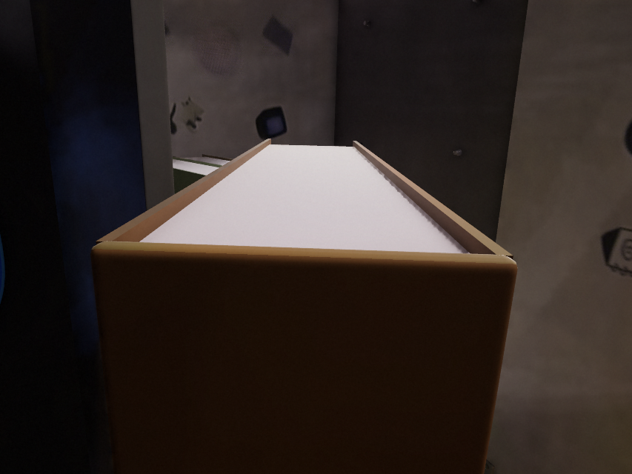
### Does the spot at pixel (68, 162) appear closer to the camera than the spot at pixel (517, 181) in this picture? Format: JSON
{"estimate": true}

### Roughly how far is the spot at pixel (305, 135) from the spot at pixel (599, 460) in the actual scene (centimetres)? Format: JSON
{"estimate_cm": 49.4}

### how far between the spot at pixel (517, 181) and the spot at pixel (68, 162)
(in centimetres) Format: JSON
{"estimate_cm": 41.4}

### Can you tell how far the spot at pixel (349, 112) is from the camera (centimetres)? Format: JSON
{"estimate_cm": 65.0}

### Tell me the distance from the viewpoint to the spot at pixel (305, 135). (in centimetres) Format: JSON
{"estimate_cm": 65.0}

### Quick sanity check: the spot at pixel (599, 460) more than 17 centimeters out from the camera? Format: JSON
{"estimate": true}

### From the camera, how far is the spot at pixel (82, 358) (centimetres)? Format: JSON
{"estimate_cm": 47.9}

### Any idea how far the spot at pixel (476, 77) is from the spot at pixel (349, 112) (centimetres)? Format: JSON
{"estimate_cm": 20.2}

